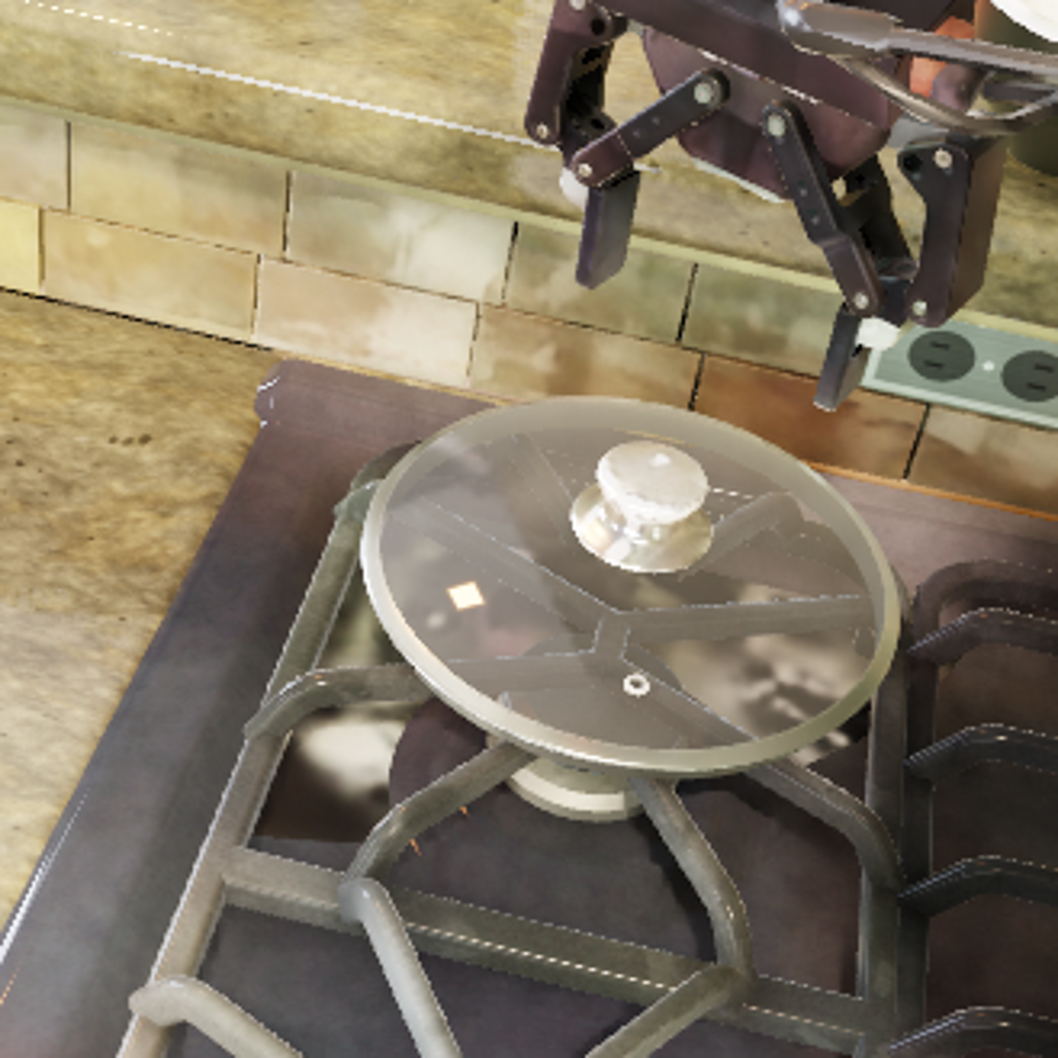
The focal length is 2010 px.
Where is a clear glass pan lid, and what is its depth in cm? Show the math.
Location: (577, 532)
Endpoints: (363, 521), (893, 654)
Apparent size = √((893 - 363)² + (654 - 521)²) = 546 px
Real size ≈ 19.2 cm
Depth = focal length × real size / apparent size = 2010 × 19.2 / 546 = 70.7 cm
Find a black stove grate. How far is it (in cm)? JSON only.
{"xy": [876, 834], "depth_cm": 65.5}
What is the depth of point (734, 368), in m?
0.867
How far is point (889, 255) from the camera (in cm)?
60.6
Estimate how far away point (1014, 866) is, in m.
0.642
